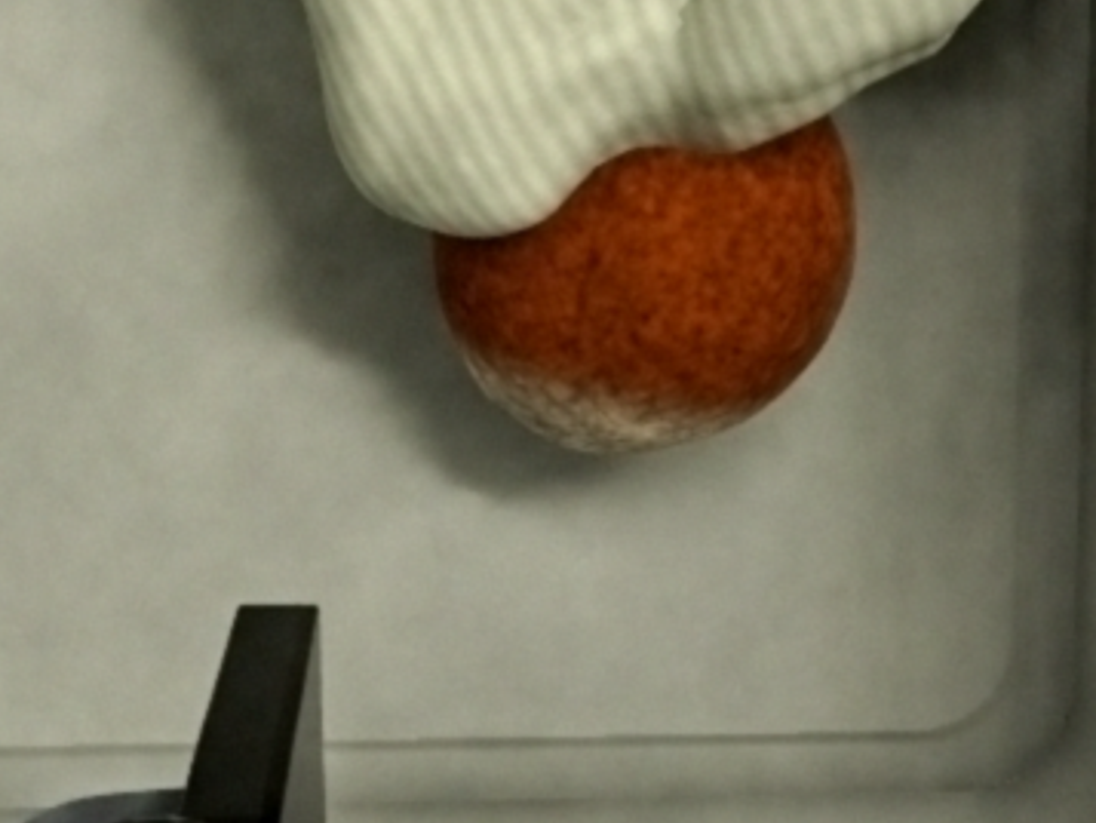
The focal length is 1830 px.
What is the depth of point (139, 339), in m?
0.350
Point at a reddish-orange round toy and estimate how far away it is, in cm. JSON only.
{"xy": [680, 323], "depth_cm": 28.3}
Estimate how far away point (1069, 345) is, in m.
0.353
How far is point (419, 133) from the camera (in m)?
0.269
